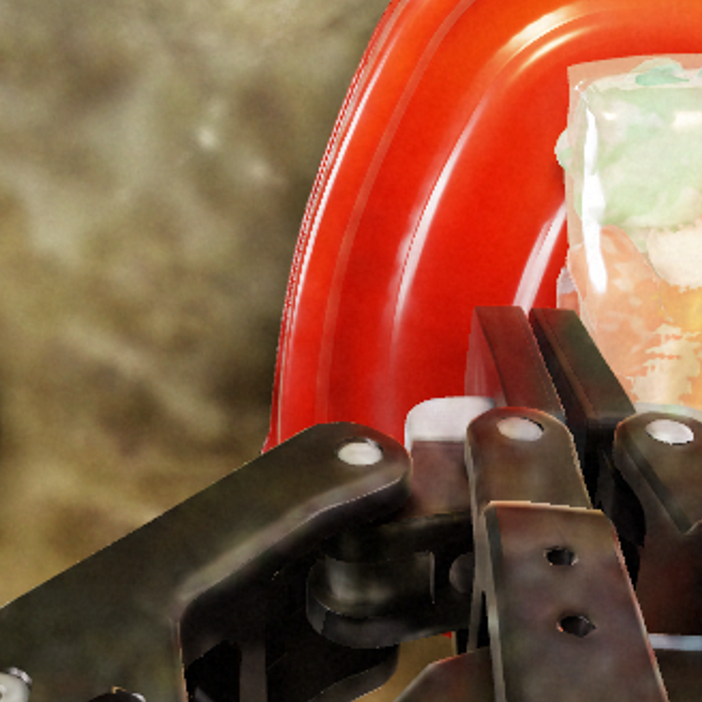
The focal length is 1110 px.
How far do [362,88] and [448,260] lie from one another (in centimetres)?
3.7

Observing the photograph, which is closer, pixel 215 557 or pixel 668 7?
pixel 215 557

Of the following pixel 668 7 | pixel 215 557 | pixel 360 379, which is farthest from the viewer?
pixel 360 379

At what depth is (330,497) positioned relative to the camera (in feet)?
0.365

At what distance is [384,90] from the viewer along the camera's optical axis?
188 mm

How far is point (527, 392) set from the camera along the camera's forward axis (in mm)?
139

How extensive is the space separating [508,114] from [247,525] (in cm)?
11.4

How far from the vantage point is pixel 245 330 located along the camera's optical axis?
0.218 meters

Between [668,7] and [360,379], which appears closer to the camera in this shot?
[668,7]

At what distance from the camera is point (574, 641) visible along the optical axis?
0.086m

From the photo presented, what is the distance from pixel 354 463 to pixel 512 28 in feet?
0.346

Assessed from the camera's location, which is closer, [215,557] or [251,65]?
[215,557]

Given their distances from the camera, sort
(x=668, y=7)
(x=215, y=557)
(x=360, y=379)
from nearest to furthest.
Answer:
(x=215, y=557)
(x=668, y=7)
(x=360, y=379)

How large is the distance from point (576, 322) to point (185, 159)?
8.3 cm

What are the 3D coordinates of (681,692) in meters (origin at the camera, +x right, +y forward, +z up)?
(0.026, 0.092, -0.027)

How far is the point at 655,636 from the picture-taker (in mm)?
99

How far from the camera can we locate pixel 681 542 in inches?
4.32

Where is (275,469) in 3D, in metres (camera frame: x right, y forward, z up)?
(-0.008, 0.115, -0.012)

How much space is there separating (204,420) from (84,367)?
0.087 feet

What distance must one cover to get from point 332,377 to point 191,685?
11.3cm

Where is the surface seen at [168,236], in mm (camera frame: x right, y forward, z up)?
(-35, 210, 22)

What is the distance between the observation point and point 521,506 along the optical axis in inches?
4.05

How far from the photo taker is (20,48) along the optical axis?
19.4 cm
